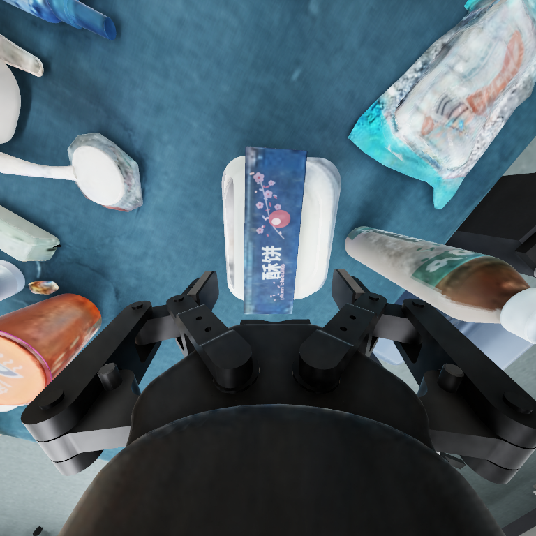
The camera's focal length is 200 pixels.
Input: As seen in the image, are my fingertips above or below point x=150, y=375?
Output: Above.
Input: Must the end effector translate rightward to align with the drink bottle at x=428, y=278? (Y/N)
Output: Y.
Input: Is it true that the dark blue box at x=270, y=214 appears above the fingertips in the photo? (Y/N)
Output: Y.
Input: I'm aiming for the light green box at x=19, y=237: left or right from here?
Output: Left.
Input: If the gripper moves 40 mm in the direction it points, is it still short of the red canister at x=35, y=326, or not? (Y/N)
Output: Y.
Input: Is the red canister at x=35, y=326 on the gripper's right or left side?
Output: Left.
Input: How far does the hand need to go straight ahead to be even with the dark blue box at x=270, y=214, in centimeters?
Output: 6.8 cm.
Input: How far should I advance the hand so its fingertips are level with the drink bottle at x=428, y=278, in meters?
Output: 0.012 m.
